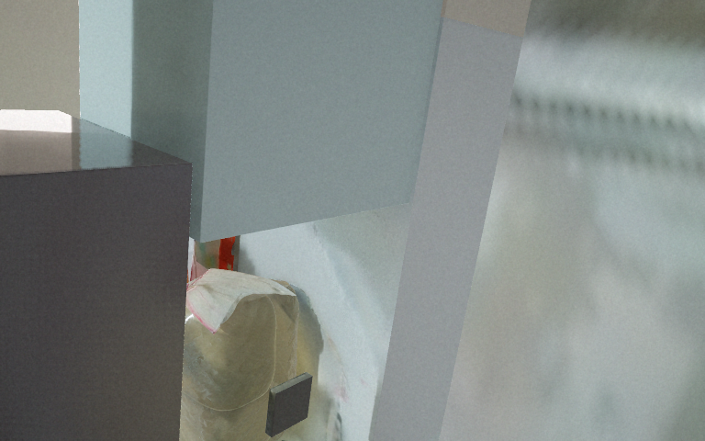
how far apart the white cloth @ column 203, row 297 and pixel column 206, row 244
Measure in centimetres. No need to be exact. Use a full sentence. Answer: The white cloth @ column 203, row 297 and pixel column 206, row 244 sit about 75 cm from each other.
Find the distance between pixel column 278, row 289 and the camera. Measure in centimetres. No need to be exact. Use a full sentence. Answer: From the lens, pixel column 278, row 289 is about 124 cm away.
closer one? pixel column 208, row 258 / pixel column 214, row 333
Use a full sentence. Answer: Of the two, pixel column 208, row 258 and pixel column 214, row 333, the one nearest the camera is pixel column 214, row 333.
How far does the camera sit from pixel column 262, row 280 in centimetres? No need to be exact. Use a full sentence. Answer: The image puts pixel column 262, row 280 at a depth of 125 cm.
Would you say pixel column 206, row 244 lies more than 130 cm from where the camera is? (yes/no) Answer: Yes.
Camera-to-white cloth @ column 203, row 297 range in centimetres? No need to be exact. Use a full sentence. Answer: The z-distance from the camera to the white cloth @ column 203, row 297 is 114 cm.
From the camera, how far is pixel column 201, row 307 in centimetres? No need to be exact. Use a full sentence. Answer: From the viewpoint of this photo, pixel column 201, row 307 is 113 cm away.
